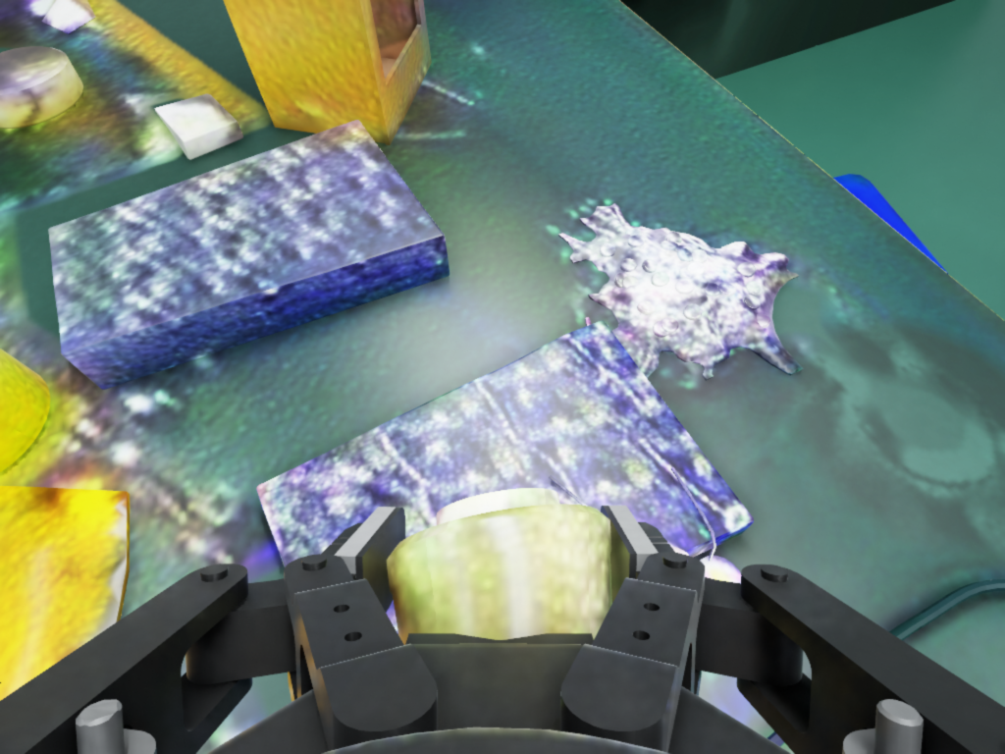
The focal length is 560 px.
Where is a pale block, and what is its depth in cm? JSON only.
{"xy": [185, 121], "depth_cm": 44.2}
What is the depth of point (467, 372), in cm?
33.6
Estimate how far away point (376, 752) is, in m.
0.034
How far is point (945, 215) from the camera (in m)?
1.435
